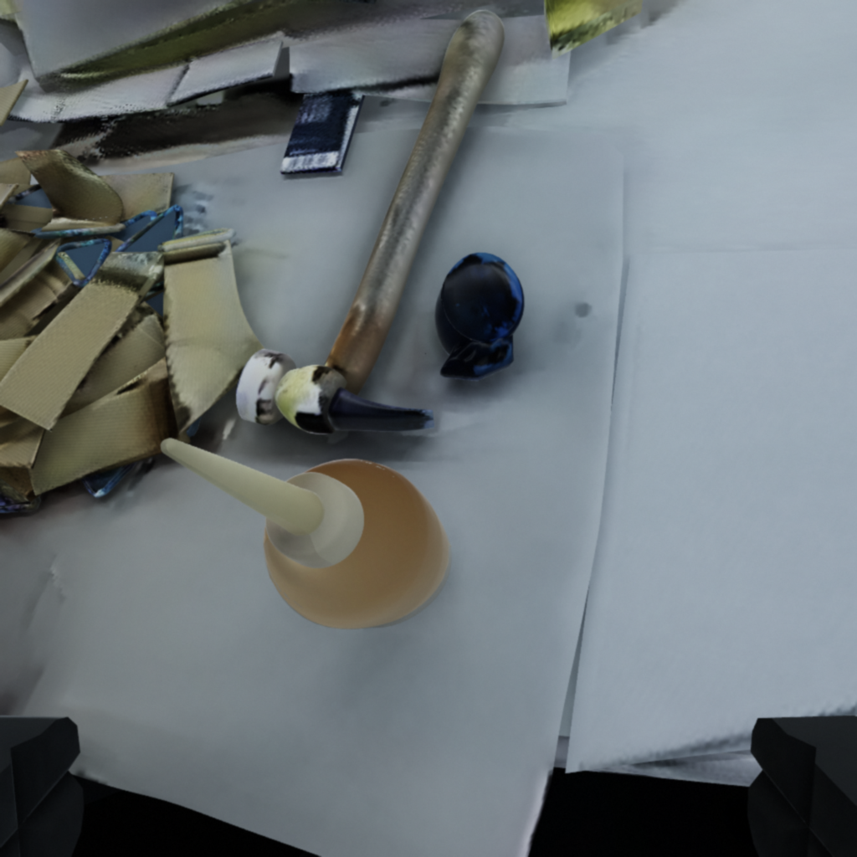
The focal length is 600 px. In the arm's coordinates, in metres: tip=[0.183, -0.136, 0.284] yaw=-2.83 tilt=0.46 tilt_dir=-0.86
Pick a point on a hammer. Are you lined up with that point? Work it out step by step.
Hammer: pixel (279, 396)
Where the gripper would land: (514, 659)
Gap right in the picture: about -0.110 m
Gap up in the picture: about 0.123 m
Picture right, in the arm's axes = (cos(yaw), sin(yaw)) = (cos(-2.83), sin(-2.83)) = (-0.952, -0.307)
Picture up, in the arm's axes = (-sin(yaw), cos(yaw)) = (0.307, -0.952)
Move = gap right * picture right + gap up * picture up = -0.110 * (-0.952, -0.307) + 0.123 * (0.307, -0.952) = (0.142, -0.083) m
New position = tip + move = (0.183, -0.136) + (0.142, -0.083) = (0.325, -0.219) m
Length of the move = sqrt(0.142^2 + (-0.083)^2) = 0.164 m
Lined up (within 0.02 m)? 0.164 >= 0.02, so no
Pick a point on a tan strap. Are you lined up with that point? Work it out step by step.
Tan strap: pixel (49, 388)
Where the gripper would land: (514, 659)
Gap right in the picture: about -0.239 m
Gap up in the picture: about 0.135 m
Picture right, in the arm's axes = (cos(yaw), sin(yaw)) = (cos(-2.83), sin(-2.83)) = (-0.952, -0.307)
Picture up, in the arm's axes = (-sin(yaw), cos(yaw)) = (0.307, -0.952)
Move = gap right * picture right + gap up * picture up = -0.239 * (-0.952, -0.307) + 0.135 * (0.307, -0.952) = (0.269, -0.055) m
New position = tip + move = (0.183, -0.136) + (0.269, -0.055) = (0.452, -0.191) m
Length of the move = sqrt(0.269^2 + (-0.055)^2) = 0.275 m
Lined up (within 0.02 m)? 0.275 >= 0.02, so no
